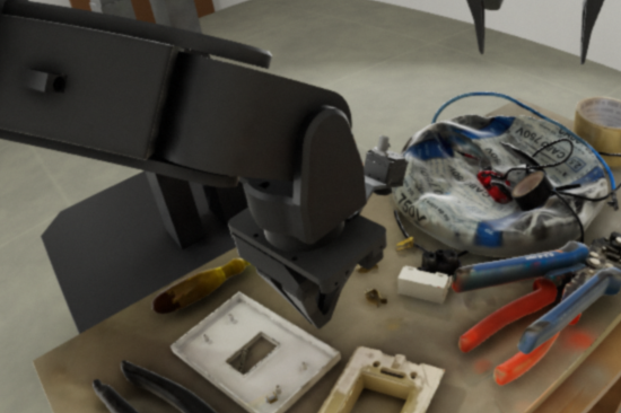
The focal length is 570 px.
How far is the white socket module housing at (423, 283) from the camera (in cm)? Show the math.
Actual span: about 4.7 cm
Edges: (397, 277), (448, 290)
Span in the image = sqrt((448 - 397)^2 + (290 - 277)^2) = 53 px
Distance = focal length * actual span / span in the image = 570 * 4.7 / 53 = 50.5 cm
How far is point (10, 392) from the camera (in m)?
1.173
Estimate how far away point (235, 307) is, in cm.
52.2
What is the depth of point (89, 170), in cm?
186.8
